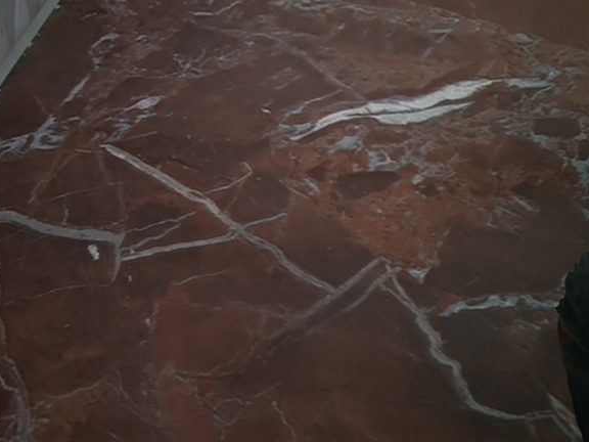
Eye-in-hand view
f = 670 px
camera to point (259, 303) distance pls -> Approx. 26.5 cm.
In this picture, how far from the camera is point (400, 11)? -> Approx. 36.0 cm.
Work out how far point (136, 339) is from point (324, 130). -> Approx. 12.8 cm.
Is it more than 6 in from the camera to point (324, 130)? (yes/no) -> Yes.
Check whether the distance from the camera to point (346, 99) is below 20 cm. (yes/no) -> No.
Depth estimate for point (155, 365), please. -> Approx. 25.5 cm.
